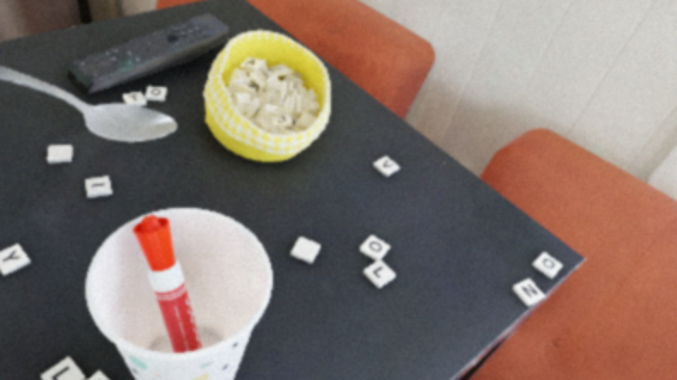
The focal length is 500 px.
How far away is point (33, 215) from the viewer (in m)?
0.378

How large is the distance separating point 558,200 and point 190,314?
19.59 inches

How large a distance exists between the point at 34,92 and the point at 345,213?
12.89 inches

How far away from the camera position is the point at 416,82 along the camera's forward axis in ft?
2.632

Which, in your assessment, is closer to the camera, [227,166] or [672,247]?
[227,166]

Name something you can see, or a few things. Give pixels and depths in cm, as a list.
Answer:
- black remote control (157,55): 52.6 cm
- yellow container (266,143): 44.4 cm
- silver spoon (118,123): 35.1 cm
- red marker (171,295): 26.1 cm

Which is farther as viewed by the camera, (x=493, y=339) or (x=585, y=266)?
(x=585, y=266)

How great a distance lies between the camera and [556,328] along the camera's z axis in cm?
63.7

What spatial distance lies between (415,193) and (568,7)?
361mm

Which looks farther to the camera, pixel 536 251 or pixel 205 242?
pixel 536 251

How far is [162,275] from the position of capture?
255 mm

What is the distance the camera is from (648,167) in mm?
676

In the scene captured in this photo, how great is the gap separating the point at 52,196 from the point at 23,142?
2.98 inches

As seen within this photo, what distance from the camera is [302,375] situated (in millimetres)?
333

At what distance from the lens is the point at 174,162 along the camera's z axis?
1.475 feet

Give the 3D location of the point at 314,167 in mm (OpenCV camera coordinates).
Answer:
(-23, -21, 481)

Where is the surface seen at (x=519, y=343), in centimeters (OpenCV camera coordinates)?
(23.3, 20.0, 66.4)

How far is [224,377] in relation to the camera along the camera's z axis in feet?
0.880
